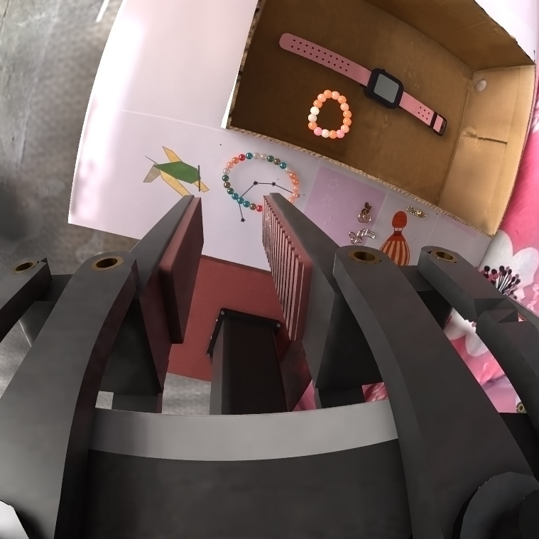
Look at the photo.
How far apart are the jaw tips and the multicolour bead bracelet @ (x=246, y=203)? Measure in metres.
around 0.200 m
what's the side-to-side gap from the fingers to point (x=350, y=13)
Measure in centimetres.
13.6 cm right
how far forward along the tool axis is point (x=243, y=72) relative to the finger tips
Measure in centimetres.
around 20.0 cm
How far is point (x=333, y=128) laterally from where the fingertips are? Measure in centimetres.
11.5 cm right
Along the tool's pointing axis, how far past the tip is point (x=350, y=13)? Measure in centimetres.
around 20.0 cm
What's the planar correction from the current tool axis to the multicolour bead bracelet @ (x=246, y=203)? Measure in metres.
0.018 m right, 0.038 m down
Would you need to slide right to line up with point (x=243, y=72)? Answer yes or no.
yes
